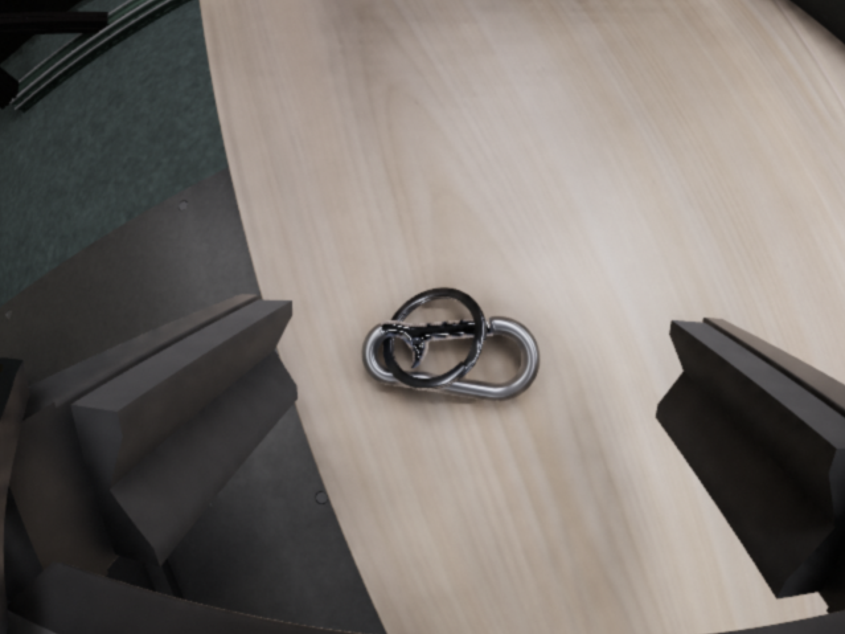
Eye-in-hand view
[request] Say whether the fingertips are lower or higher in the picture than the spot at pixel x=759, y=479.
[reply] higher
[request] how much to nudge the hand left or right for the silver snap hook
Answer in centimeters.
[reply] left: 0.9
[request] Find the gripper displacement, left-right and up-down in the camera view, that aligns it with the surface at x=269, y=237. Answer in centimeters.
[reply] left: 6.7 / up: 2.1
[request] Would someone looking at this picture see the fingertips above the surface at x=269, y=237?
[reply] no
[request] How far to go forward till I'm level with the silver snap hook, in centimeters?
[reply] 1.5
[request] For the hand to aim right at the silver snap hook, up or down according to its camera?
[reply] down
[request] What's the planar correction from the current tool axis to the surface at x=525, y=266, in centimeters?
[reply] right: 1.3 / up: 1.1
